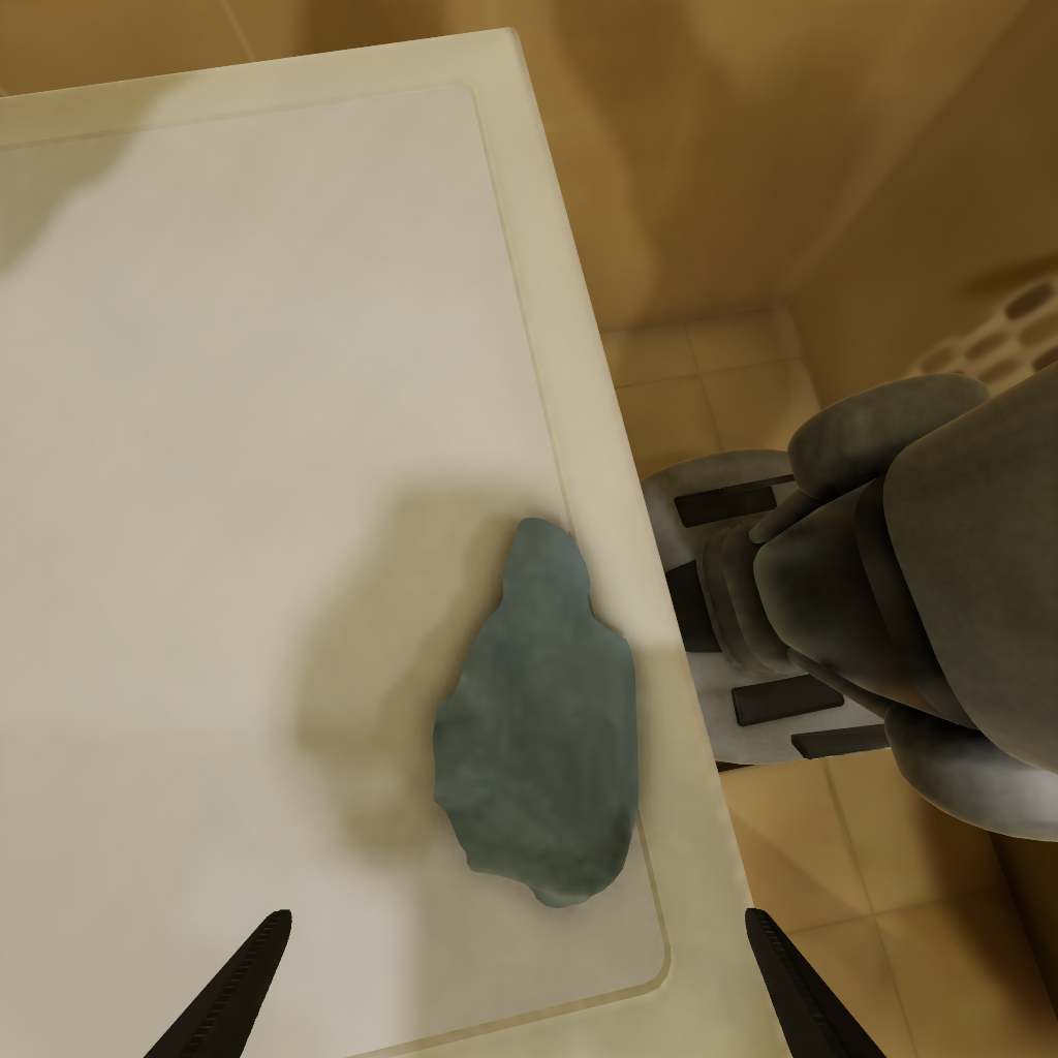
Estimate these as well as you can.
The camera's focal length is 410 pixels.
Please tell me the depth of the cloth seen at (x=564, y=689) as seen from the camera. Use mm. 133
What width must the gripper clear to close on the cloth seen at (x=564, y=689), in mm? 65
